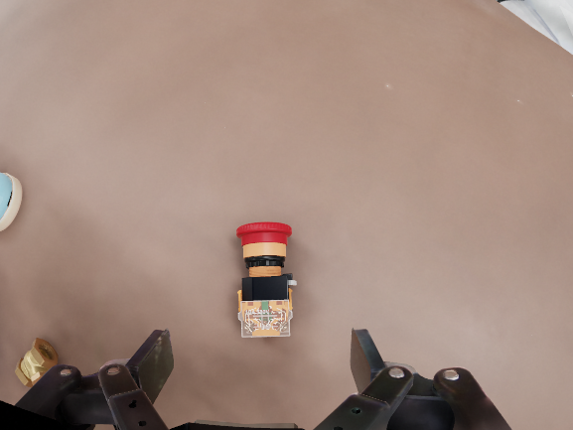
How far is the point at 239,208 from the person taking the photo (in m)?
0.258

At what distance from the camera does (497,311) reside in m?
0.224

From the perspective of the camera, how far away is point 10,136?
0.297 m

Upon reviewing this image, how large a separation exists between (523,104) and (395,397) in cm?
37.4

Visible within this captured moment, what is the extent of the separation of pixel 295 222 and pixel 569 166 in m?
0.320

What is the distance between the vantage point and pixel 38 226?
0.839ft

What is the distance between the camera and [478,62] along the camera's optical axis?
0.319 metres

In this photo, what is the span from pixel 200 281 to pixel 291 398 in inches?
4.35

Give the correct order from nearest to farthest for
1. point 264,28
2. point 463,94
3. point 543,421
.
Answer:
point 543,421 < point 463,94 < point 264,28

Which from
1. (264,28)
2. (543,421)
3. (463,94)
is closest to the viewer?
(543,421)

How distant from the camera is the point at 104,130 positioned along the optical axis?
11.42 inches

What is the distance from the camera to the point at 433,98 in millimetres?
296

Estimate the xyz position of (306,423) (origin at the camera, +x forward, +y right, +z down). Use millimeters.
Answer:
(201, 15, 149)

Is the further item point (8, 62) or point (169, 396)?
point (8, 62)

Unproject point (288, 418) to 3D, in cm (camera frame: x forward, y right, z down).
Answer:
(20.3, 0.2, 14.5)

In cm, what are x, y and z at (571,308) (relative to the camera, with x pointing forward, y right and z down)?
(21.9, 27.2, 8.7)

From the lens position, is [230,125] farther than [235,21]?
No

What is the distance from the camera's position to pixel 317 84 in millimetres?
301

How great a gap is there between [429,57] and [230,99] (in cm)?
22.7

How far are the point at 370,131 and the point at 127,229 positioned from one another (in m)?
0.229

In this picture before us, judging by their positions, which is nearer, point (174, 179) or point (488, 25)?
point (174, 179)

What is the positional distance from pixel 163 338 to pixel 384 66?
1.049 ft

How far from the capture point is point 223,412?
204 millimetres
